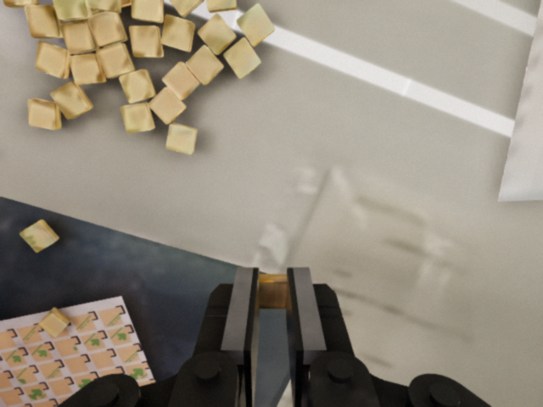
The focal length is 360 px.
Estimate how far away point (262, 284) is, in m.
0.111
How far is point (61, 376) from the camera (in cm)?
19.1
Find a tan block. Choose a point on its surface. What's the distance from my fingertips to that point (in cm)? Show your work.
Where the fingertips would meet: pixel (272, 305), depth ≈ 11.0 cm
Tan block: pixel (139, 84), depth ≈ 13.8 cm
Ahead = object depth - fingertip depth = 13.8 - 11.0 = 2.8 cm
Right of the fingertips ≈ -5.1 cm
Down from the fingertips ≈ -7.7 cm
Straight-line distance = sqrt(ahead^2 + right^2 + down^2) = sqrt(2.8^2 + (-5.1)^2 + (-7.7)^2) = 9.7 cm
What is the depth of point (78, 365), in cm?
18.9
